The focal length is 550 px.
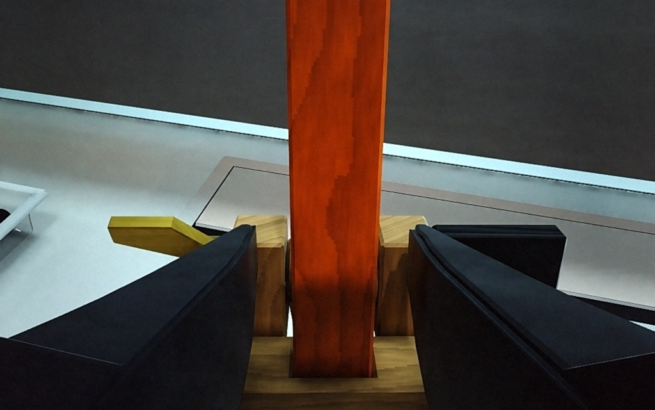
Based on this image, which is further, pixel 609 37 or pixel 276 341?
pixel 609 37

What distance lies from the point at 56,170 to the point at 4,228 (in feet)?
0.39

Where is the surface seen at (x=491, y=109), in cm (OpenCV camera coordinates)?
(12.4, -7.2, 41.9)

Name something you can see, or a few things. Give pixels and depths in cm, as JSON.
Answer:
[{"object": "orange wooden bar", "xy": [333, 73], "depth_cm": 8.8}]

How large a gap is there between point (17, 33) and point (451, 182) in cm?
39.8

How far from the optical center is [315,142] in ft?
0.30

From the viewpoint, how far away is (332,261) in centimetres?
10.2

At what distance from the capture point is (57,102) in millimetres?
549

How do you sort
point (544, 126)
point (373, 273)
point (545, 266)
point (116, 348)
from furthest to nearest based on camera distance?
point (544, 126) > point (545, 266) > point (373, 273) > point (116, 348)

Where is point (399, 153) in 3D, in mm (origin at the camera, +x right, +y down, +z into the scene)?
(63, -45, 485)

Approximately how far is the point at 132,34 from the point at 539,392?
47.2cm

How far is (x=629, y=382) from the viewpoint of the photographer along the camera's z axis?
0.04 meters

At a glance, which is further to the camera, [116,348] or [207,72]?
[207,72]

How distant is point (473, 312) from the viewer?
6.6 cm

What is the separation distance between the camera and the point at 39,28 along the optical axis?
0.48 meters

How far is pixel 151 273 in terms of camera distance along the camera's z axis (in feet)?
0.25

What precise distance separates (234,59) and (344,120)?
379 millimetres

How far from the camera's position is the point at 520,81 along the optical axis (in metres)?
0.40
